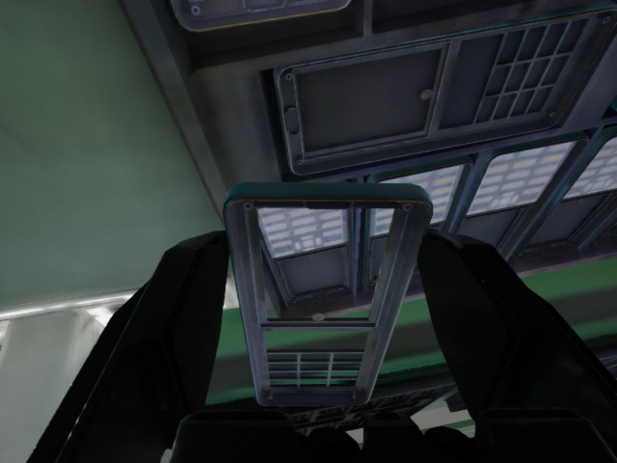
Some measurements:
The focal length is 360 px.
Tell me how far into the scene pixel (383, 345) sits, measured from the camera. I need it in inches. 5.7 in.
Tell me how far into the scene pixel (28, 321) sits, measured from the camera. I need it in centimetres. Roughly 24.0 cm from the viewpoint.
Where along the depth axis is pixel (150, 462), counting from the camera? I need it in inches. 2.5 in from the camera.
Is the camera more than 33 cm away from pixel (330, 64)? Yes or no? No
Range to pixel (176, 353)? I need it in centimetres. That's 6.0 cm.
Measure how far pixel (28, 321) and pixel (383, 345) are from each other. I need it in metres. Approximately 0.237 m.
